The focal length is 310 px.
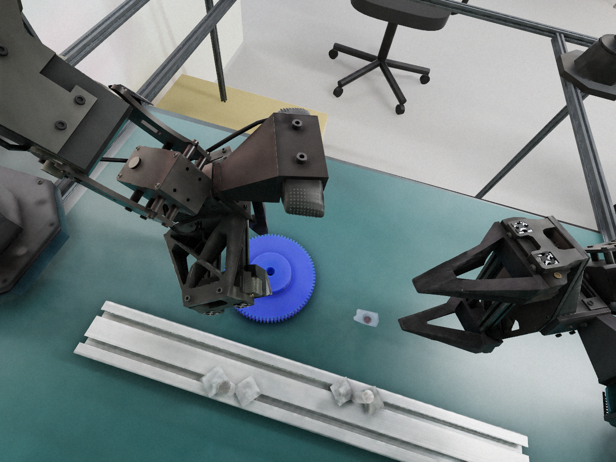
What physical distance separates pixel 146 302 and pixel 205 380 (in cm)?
13.5

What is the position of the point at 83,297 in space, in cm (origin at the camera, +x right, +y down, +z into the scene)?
(-28.3, 8.4, 38.6)

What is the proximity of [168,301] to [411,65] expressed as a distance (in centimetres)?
194.1

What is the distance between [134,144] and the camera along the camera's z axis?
0.51m

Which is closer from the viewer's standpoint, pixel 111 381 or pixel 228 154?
pixel 228 154

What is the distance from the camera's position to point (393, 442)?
0.33m

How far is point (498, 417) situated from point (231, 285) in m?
0.37

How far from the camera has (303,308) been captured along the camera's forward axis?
0.41m

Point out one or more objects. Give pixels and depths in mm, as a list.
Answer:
- silver aluminium rail (327, 405): 330 mm

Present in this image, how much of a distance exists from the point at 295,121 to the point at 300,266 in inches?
9.76

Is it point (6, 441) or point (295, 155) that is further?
point (6, 441)

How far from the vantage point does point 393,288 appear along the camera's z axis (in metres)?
0.44

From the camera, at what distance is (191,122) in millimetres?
550

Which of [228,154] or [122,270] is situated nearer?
[228,154]

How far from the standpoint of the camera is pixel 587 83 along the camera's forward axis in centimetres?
70.5

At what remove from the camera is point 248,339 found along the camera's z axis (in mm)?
383

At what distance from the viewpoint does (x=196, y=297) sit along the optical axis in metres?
0.23

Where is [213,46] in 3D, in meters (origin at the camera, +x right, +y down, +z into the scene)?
(-0.341, -0.664, 1.104)
